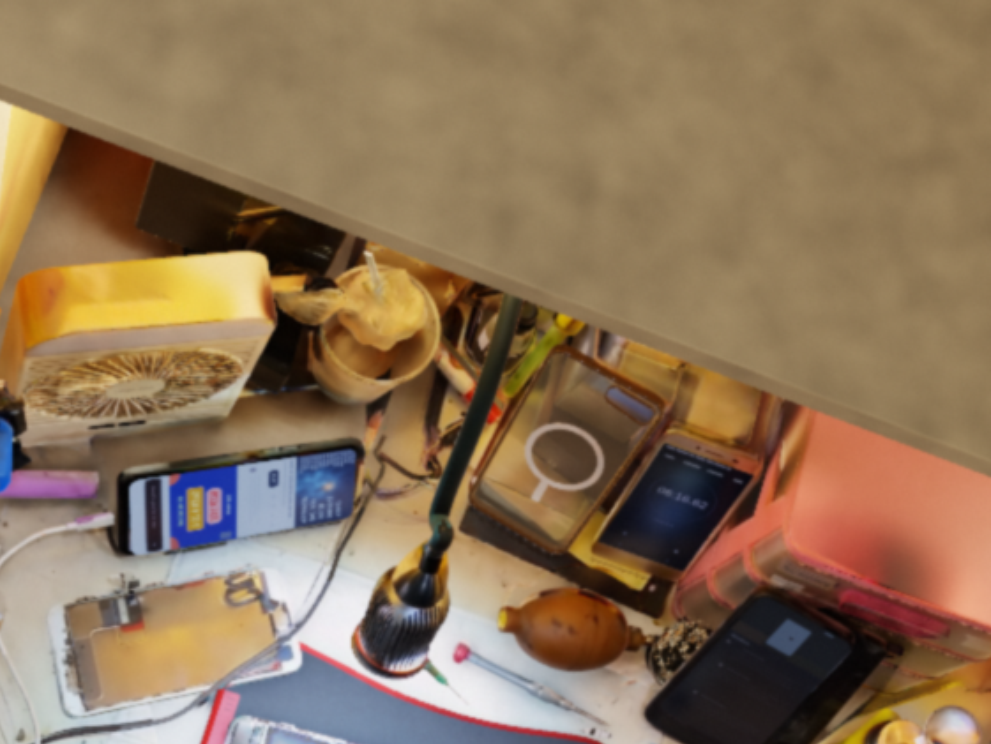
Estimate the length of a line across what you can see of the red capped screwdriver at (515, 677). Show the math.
Physical span ≈ 12.2 cm
Edges: (454, 647), (609, 725)
Span in the image = sqrt((609 - 454)^2 + (725 - 647)^2) = 174 px
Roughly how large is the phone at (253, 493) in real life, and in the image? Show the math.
Physical span ≈ 16.6 cm
Edges: (116, 513), (363, 478)
Span in the image = sqrt((363 - 116)^2 + (513 - 478)^2) = 249 px
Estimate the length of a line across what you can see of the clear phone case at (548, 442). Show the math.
Physical span ≈ 8.3 cm
Edges: (510, 420), (616, 481)
Span in the image = sqrt((616 - 510)^2 + (481 - 420)^2) = 122 px
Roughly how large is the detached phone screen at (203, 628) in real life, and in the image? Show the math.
Physical span ≈ 15.6 cm
Edges: (56, 659), (291, 610)
Span in the image = sqrt((291 - 56)^2 + (659 - 610)^2) = 240 px
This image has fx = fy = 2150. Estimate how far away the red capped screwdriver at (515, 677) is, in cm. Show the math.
Depth = focal length * physical span / span in the image = 2150 * 12.2 / 174 = 150.7 cm
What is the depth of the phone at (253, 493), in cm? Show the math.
Depth = focal length * physical span / span in the image = 2150 * 16.6 / 249 = 143.3 cm
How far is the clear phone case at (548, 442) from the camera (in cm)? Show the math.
Depth = focal length * physical span / span in the image = 2150 * 8.3 / 122 = 146.3 cm
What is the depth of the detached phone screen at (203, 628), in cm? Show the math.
Depth = focal length * physical span / span in the image = 2150 * 15.6 / 240 = 139.8 cm
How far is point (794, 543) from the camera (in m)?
1.332
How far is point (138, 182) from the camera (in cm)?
150.8
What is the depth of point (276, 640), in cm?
143.1
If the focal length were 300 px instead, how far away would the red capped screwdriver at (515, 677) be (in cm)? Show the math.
Depth = focal length * physical span / span in the image = 300 * 12.2 / 174 = 21.0 cm
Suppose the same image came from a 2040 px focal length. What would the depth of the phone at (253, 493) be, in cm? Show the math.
Depth = focal length * physical span / span in the image = 2040 * 16.6 / 249 = 136.0 cm
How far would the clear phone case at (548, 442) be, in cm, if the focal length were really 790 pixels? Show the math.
Depth = focal length * physical span / span in the image = 790 * 8.3 / 122 = 53.7 cm
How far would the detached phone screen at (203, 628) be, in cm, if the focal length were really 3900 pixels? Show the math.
Depth = focal length * physical span / span in the image = 3900 * 15.6 / 240 = 253.5 cm
